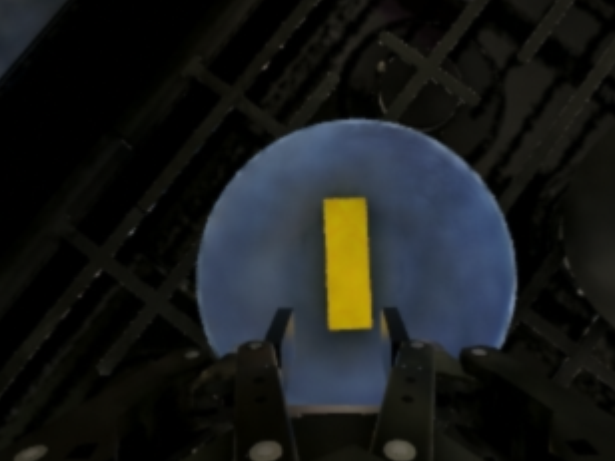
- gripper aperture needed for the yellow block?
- 27 millimetres.
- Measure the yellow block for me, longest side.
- 81 millimetres.
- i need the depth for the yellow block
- 256 millimetres.
